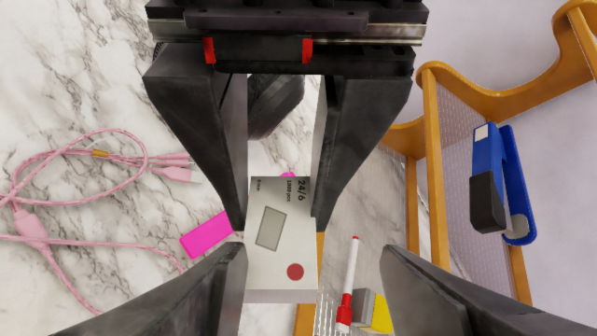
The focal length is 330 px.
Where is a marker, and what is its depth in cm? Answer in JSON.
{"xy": [353, 253], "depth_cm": 40.2}
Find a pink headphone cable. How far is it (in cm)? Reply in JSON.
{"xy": [27, 232], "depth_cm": 25.6}
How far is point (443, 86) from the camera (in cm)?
41.3
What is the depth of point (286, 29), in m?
0.089
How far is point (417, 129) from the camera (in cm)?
48.9
